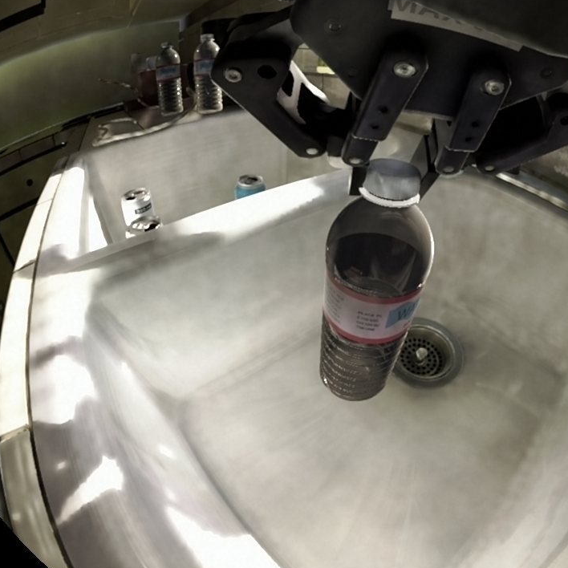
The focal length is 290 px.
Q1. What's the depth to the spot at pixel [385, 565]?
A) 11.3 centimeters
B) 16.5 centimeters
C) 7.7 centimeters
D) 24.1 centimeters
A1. B

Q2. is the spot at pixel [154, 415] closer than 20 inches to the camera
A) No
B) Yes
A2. B

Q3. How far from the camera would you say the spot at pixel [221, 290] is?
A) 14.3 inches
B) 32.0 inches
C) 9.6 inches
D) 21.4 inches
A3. C

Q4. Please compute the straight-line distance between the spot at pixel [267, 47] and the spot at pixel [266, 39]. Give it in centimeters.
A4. 0.4 centimeters

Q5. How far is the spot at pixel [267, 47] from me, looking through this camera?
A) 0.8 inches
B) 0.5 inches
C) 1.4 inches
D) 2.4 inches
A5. D

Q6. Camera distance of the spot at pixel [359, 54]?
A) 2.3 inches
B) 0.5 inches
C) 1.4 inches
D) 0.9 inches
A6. A

